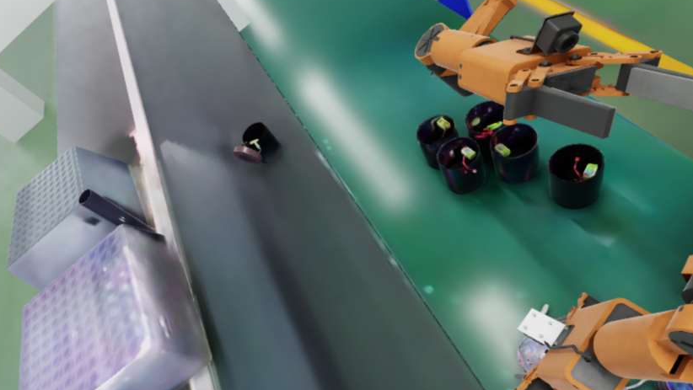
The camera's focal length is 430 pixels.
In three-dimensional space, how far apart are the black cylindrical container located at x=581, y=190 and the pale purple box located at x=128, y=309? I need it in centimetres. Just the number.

73.2

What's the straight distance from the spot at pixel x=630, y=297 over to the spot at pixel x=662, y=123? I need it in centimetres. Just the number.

120.0

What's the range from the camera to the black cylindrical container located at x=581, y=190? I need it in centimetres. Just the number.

61.5

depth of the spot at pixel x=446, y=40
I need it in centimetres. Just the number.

55.7

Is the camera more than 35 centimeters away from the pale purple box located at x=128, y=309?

Yes.

